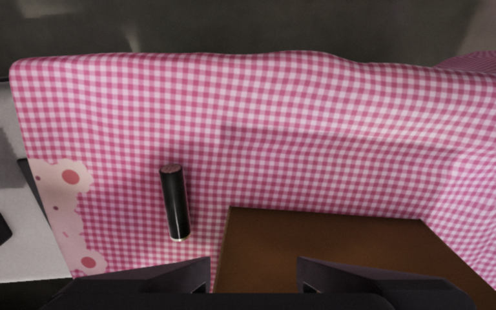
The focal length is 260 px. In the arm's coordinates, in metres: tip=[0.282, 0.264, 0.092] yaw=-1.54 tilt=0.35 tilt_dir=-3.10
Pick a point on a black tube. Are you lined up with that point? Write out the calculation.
Black tube: pixel (175, 230)
Spot straight below the gripper: (250, 164)
Error right in the picture ~ -0.071 m
Error up in the picture ~ -0.060 m
Picture right, in the arm's axes = (cos(yaw), sin(yaw)) = (cos(-1.54), sin(-1.54)) = (0.031, -1.000)
Picture up, in the arm's axes = (-sin(yaw), cos(yaw)) = (1.000, 0.031)
Move = error right * picture right + error up * picture up = -0.071 * (0.031, -1.000) + (-0.060) * (1.000, 0.031) = (-0.062, 0.069) m
Target = tip + move = (0.282, 0.264) + (-0.062, 0.069) = (0.220, 0.333) m
Distance to move = sqrt((-0.062)**2 + 0.069**2) = 0.093 m
Lined up (within 0.02 m)? 0.093 >= 0.02, so no
